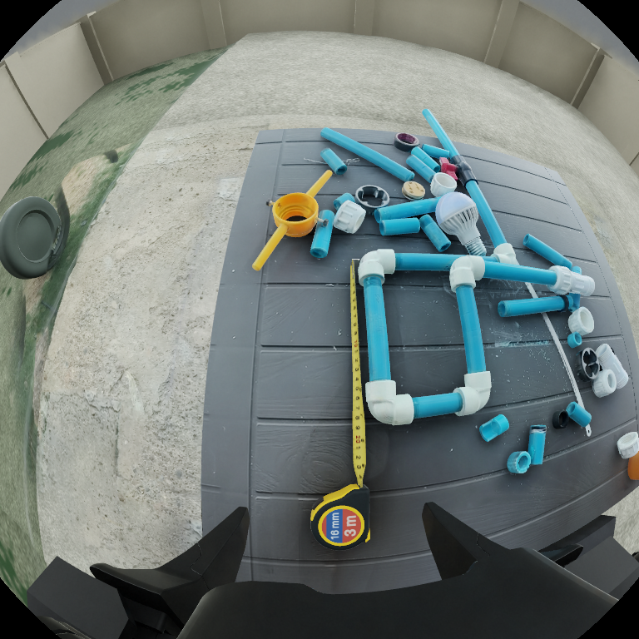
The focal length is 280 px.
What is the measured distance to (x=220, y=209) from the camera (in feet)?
4.275

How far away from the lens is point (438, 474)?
253mm

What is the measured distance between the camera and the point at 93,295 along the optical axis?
1105mm

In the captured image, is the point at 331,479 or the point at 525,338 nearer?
the point at 331,479

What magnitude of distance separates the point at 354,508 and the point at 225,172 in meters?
1.679

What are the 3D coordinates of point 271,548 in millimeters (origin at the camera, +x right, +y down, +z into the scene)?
(-50, 238, 224)

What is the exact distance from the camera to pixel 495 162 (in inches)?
18.16

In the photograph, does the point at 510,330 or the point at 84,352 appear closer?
the point at 510,330

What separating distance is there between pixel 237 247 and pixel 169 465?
0.910 m

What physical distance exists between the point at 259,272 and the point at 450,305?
24.4 centimetres

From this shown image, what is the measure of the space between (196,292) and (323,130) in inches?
34.81

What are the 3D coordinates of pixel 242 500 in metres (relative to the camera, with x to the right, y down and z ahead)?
(-0.080, 0.187, 0.244)

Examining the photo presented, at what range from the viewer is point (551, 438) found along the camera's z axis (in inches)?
10.17

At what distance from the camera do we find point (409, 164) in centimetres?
42.3

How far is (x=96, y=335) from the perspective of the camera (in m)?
1.029

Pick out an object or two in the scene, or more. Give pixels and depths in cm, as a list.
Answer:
- tape measure (343, 511): 21.4 cm
- blue pipe assembly (462, 397): 25.6 cm
- long blue pipe (389, 165): 40.6 cm
- white led bulb (453, 214): 32.5 cm

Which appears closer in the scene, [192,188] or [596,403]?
[596,403]

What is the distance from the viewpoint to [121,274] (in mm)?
1156
